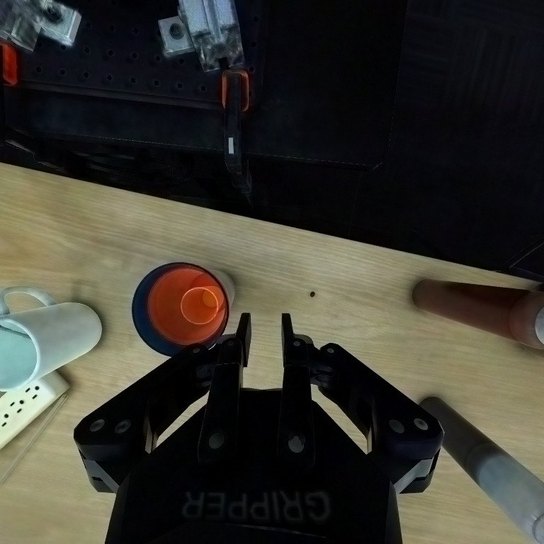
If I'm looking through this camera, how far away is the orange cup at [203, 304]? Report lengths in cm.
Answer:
I'd say 27.8 centimetres.
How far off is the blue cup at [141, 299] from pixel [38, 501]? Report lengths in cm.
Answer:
The distance is about 41.9 centimetres.
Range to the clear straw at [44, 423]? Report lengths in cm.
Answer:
Somewhere near 30.5 centimetres.
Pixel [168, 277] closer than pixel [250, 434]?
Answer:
No
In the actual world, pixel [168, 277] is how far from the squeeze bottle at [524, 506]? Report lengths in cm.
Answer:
My estimate is 38.5 centimetres.
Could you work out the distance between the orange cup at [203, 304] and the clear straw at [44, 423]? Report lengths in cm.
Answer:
It's about 29.9 centimetres.
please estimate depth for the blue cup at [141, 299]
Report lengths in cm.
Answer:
19.3 centimetres, roughly.
